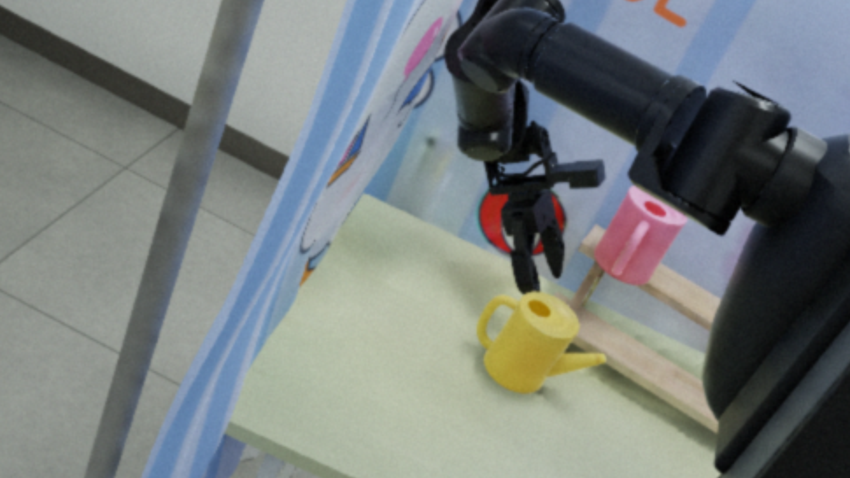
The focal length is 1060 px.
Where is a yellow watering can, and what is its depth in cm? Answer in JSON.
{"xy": [540, 347], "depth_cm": 147.7}
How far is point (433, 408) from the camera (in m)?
1.434
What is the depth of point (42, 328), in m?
2.268
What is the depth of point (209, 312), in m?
2.507
